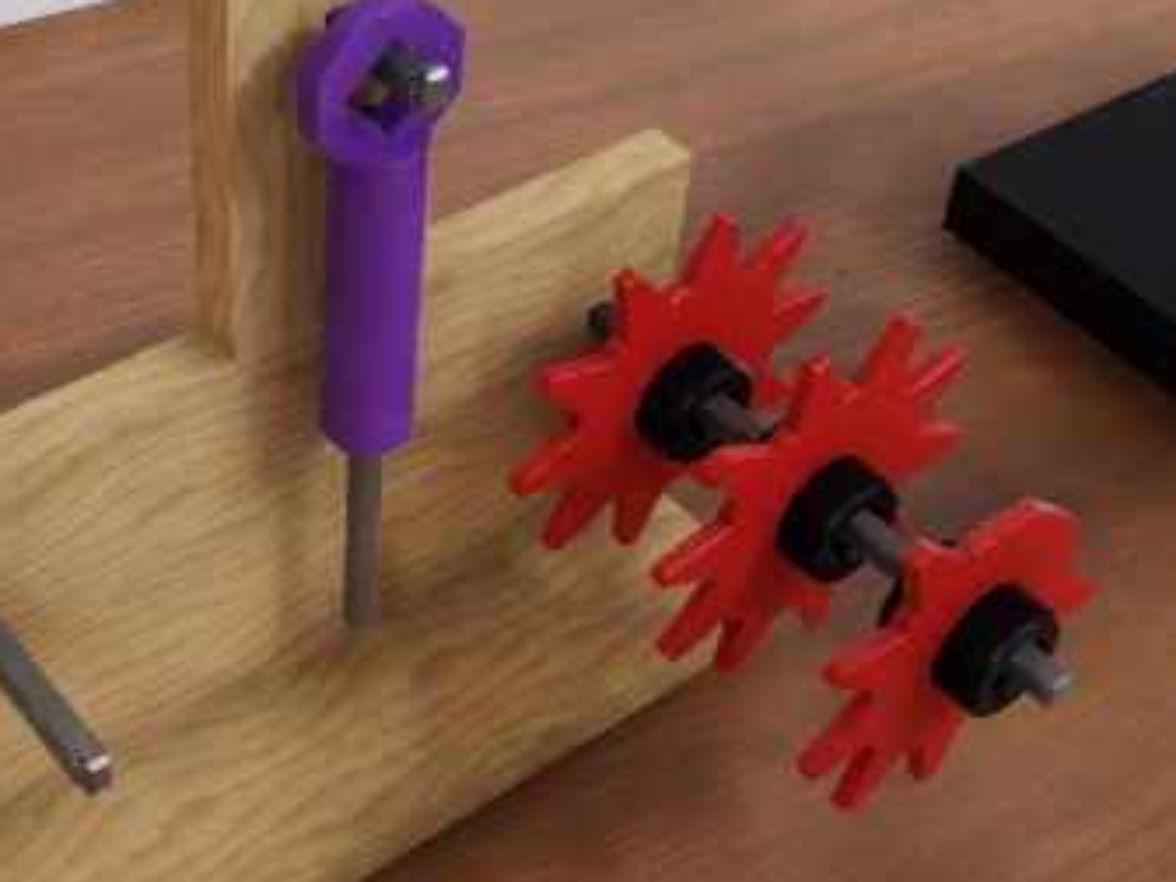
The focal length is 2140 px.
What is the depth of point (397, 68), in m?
0.342
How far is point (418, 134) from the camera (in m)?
0.359
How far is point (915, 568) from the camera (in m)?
0.360
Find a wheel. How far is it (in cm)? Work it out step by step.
Position in the image: (803, 519)
Edges: (658, 649), (952, 343)
Size in the image = sqrt((952 - 658)**2 + (649 - 343)**2) = 424 px
Real size ~ 8.3 cm
Distance = focal length * real size / size in the image = 2140 * 8.3 / 424 = 41.9 cm
